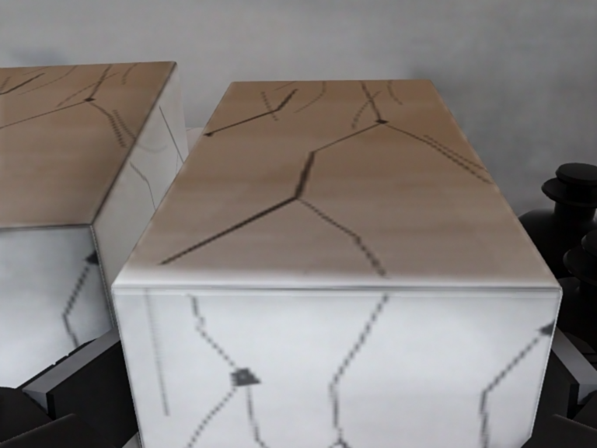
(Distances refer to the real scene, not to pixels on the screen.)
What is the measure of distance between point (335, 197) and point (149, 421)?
0.06 m

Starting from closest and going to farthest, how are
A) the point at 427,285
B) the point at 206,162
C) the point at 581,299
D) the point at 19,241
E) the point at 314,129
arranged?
the point at 427,285, the point at 19,241, the point at 206,162, the point at 314,129, the point at 581,299

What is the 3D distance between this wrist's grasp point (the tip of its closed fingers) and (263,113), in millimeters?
75

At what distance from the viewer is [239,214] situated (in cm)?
12.4

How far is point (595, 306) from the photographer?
1.014 ft

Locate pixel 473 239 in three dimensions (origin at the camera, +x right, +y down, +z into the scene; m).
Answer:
(0.033, 0.003, 0.112)

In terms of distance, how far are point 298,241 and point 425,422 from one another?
0.138 ft

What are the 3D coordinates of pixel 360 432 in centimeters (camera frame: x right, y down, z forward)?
(1.2, 4.0, 11.4)

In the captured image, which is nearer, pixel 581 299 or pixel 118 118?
pixel 118 118

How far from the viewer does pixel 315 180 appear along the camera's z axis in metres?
0.14

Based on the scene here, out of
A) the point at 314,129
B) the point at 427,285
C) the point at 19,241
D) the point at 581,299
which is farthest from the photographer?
the point at 581,299

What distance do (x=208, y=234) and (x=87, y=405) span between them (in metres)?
0.04

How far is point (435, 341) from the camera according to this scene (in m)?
0.10

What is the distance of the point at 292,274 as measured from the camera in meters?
0.10

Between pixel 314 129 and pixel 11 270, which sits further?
pixel 314 129

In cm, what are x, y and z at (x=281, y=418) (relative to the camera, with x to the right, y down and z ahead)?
(-0.3, 3.7, 11.3)

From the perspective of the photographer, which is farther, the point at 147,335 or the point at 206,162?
the point at 206,162

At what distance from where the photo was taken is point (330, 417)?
0.367 feet

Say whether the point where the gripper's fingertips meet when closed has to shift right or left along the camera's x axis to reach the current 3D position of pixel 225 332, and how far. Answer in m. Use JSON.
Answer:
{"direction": "left", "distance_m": 0.021}

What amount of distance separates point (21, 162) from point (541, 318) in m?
0.13

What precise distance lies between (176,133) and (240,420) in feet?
0.48

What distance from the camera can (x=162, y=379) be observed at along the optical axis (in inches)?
4.31

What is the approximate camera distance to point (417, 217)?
121mm

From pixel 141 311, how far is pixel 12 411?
0.082 feet

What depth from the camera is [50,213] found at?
0.411ft

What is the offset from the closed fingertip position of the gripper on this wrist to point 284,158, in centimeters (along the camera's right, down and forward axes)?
(-1.2, -4.5, 0.1)

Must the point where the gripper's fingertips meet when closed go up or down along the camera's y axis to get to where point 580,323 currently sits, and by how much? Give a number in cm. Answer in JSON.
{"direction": "down", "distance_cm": 2.3}
